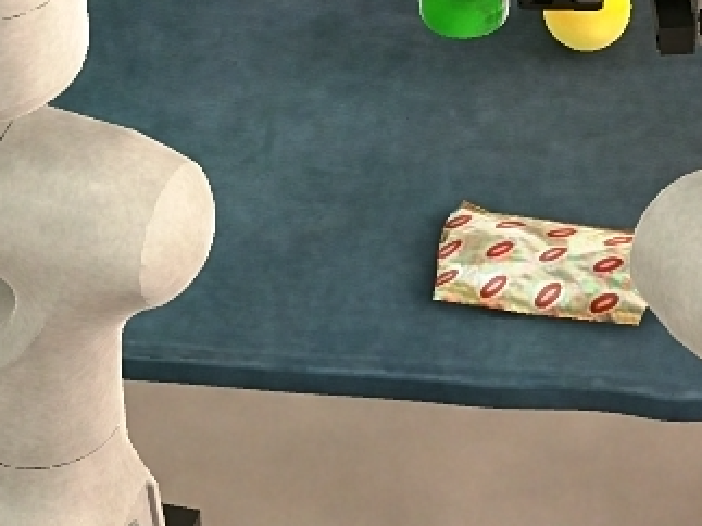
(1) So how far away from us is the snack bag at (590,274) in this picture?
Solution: 12.3 feet
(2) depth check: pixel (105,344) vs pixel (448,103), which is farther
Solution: pixel (448,103)
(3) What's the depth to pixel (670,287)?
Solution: 10.7 feet
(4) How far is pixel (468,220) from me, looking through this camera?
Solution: 12.5 feet
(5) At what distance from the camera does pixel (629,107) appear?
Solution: 12.8 feet
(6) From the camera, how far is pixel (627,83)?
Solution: 12.9 feet
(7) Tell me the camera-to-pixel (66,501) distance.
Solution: 11.4 feet
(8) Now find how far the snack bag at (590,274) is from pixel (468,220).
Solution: 0.4 feet
